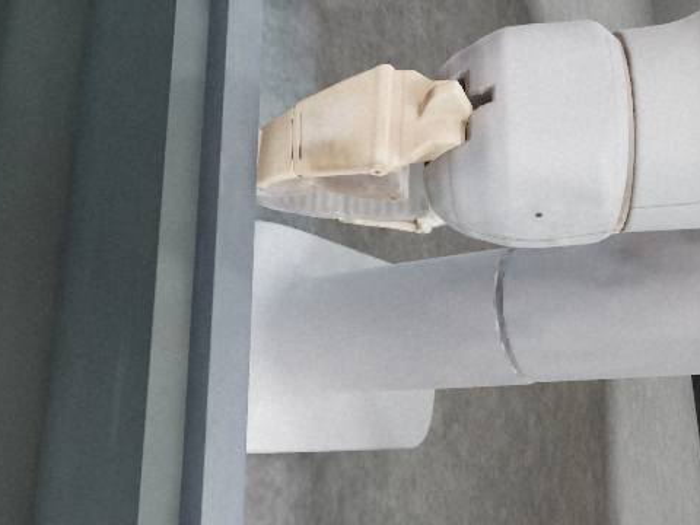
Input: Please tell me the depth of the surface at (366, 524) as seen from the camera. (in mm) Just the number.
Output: 1320
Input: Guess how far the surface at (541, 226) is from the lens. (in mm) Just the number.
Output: 206
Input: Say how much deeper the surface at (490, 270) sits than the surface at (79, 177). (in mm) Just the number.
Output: 308
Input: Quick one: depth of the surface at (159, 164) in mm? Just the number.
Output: 224
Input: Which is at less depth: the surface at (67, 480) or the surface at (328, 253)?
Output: surface at (67, 480)
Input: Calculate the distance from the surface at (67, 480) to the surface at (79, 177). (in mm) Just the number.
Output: 139
